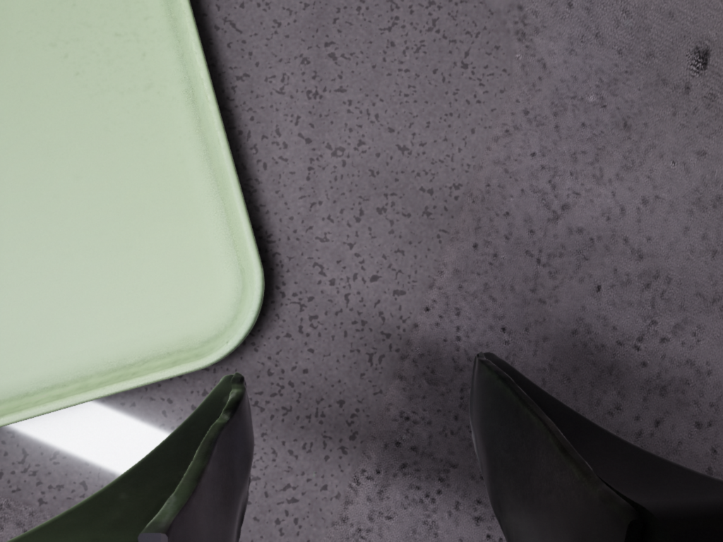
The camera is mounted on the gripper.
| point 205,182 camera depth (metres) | 0.232 |
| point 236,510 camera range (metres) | 0.102 |
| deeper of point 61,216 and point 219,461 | point 61,216 |
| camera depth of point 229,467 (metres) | 0.098 |
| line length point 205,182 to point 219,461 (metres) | 0.162 |
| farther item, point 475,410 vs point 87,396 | point 87,396 |
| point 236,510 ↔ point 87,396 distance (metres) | 0.128 |
